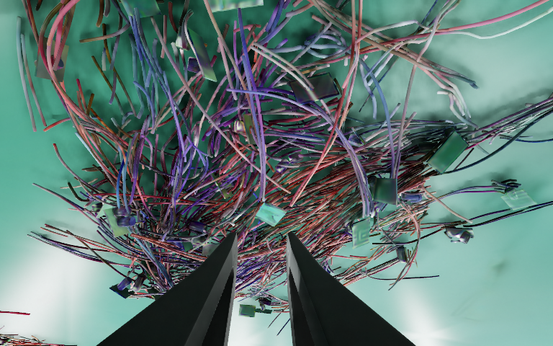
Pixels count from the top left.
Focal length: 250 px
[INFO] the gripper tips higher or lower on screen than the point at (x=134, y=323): Higher.
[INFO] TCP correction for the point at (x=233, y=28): 1cm to the left, then 9cm up.
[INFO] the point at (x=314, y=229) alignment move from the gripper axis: 4cm to the right, then 6cm down.
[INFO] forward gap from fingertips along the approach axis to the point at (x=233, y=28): 6cm.
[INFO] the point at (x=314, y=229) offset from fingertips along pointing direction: 8cm.
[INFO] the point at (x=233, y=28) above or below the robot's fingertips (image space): Above.
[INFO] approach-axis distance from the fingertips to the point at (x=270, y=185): 6cm.
